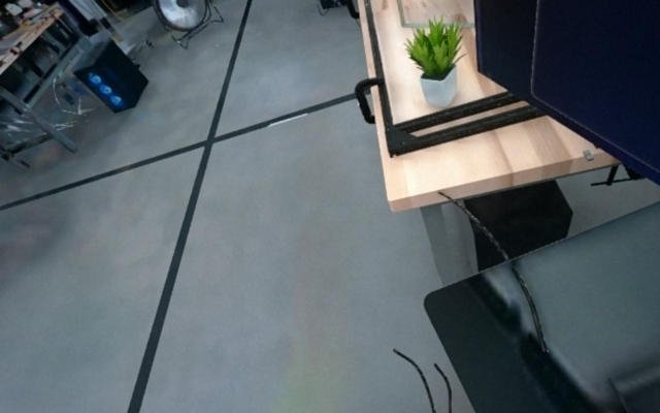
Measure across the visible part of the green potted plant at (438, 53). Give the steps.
Real span ≈ 16.1 cm
Endpoints: (429, 21), (452, 99)
Apparent span = √((452 - 429)² + (99 - 21)²) = 81 px
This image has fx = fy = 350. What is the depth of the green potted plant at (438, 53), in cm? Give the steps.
Distance = focal length × real span / apparent span = 350 × 16.1 / 81 = 69.6 cm
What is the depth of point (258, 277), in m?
1.710
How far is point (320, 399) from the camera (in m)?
1.285
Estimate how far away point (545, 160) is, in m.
0.586
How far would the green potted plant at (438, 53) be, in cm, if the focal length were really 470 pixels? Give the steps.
Distance = focal length × real span / apparent span = 470 × 16.1 / 81 = 93.4 cm
